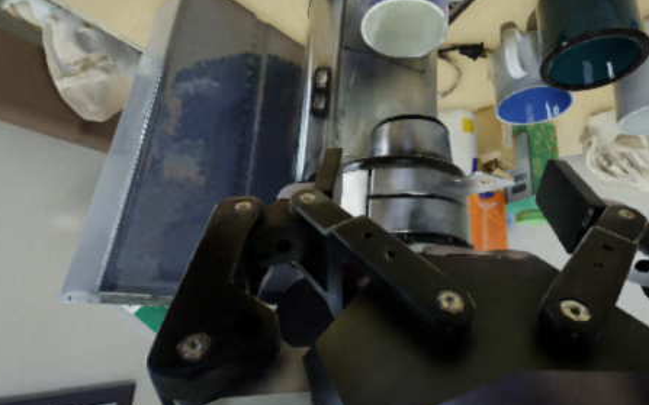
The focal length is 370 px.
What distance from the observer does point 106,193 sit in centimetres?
40.0

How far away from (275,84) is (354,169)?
0.823 ft

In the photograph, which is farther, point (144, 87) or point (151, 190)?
point (144, 87)

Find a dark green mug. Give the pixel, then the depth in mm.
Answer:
(585, 38), 325 mm

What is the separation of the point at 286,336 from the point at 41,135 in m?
1.141

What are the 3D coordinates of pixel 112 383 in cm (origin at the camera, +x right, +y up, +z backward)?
(-62.9, -54.9, -123.5)

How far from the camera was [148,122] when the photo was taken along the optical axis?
37.1 centimetres

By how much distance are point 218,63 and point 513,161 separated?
0.504 metres

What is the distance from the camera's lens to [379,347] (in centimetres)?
7.4

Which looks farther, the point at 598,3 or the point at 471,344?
the point at 598,3

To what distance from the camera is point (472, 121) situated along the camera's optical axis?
0.636m

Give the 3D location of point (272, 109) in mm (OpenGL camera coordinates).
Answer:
(-61, 116, -466)

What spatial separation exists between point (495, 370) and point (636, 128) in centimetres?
54.0

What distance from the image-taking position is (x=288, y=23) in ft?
1.615

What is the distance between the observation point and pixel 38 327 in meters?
1.114

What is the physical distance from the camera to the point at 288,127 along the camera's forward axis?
1.565 feet

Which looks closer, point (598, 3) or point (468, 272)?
point (468, 272)

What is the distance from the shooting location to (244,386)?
0.076 metres
